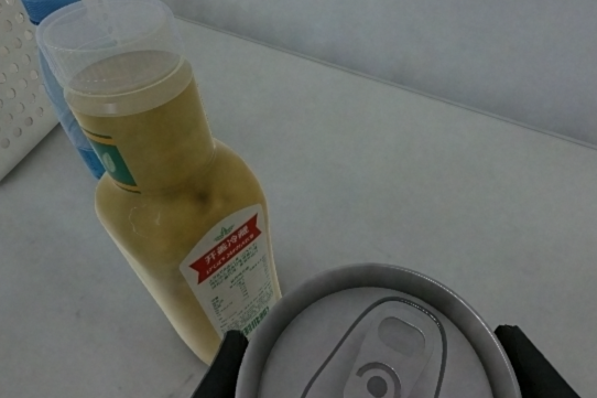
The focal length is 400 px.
(1) How far are the gripper fingertips from the yellow bottle at (175, 246)?
Solution: 91 mm
